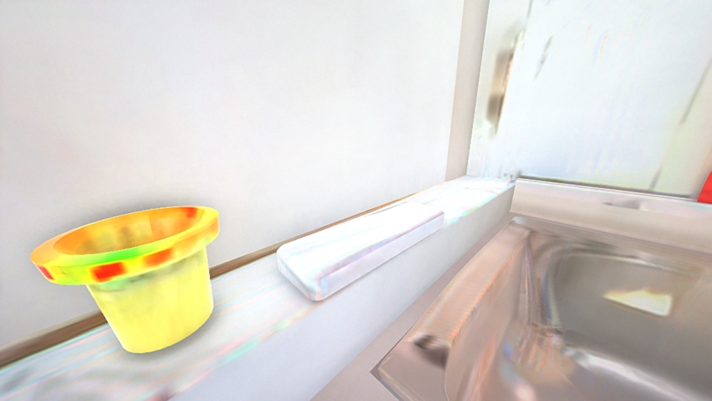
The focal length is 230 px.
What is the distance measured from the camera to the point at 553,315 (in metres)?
0.369

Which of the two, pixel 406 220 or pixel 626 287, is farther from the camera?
pixel 626 287

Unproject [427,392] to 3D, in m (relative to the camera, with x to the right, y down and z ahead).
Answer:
(0.045, 0.122, 0.146)

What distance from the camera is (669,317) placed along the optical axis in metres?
0.288

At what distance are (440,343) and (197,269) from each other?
17.6cm

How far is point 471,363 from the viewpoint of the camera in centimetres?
23.8

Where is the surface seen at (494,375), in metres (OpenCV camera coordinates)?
(0.185, 0.233, 0.307)

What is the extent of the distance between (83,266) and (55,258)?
0.013 m

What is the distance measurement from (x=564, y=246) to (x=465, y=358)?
0.846ft

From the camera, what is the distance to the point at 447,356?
173 mm

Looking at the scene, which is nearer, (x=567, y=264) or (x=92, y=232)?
(x=92, y=232)

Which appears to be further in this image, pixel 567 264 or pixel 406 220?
pixel 567 264

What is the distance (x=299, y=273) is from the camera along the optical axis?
0.484ft

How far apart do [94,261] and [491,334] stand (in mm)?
358

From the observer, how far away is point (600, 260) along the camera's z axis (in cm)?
32.4

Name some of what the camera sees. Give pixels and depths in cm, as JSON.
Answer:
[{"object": "white box", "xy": [360, 237], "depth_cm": 18.5}, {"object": "yellow container", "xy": [150, 252], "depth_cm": 8.9}]

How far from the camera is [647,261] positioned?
0.965ft

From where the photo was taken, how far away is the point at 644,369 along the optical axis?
1.009 feet
